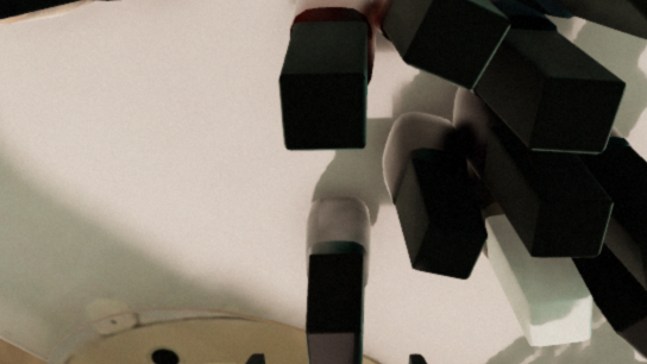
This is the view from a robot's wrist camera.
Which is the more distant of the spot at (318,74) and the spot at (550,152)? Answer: the spot at (550,152)
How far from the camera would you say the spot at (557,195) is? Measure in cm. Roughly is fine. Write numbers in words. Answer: ten centimetres
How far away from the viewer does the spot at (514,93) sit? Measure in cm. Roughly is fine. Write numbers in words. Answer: ten centimetres
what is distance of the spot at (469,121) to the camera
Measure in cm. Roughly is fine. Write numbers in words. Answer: fourteen centimetres
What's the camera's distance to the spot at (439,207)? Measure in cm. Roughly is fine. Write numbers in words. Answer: twelve centimetres
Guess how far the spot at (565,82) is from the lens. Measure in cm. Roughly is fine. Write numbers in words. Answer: eight centimetres
